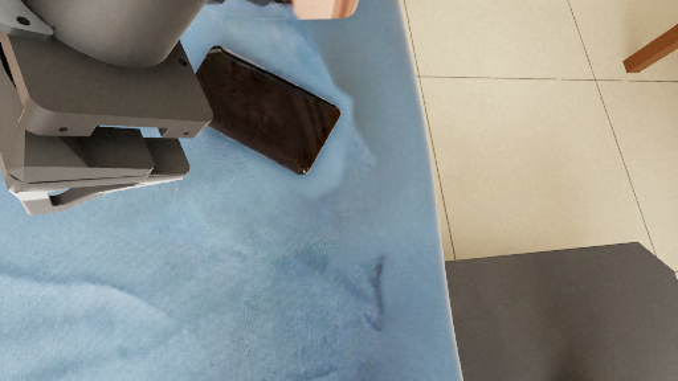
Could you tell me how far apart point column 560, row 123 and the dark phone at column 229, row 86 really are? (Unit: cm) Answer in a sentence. I get 105.5 centimetres.
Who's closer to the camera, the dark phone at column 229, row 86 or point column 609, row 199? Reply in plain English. The dark phone at column 229, row 86, by the look of it.
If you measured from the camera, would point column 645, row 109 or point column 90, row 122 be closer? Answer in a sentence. Point column 90, row 122 is closest.
